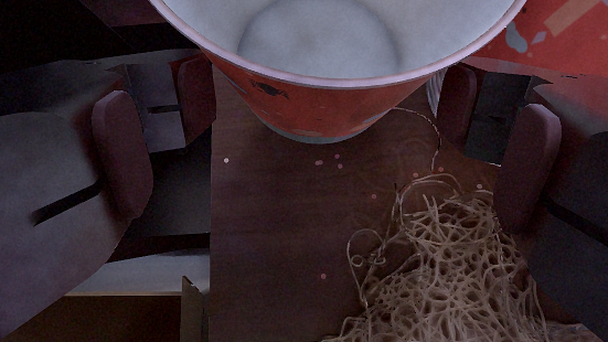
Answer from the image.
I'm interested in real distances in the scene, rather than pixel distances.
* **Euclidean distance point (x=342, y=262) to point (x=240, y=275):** 9.4 centimetres
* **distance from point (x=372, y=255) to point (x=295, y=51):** 18.7 centimetres
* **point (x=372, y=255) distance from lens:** 26.2 centimetres
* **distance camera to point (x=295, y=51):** 23.1 centimetres
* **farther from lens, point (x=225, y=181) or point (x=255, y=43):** Point (x=225, y=181)
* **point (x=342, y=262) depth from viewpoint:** 26.6 centimetres
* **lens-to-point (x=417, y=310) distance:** 22.7 centimetres
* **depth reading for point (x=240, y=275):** 27.2 centimetres
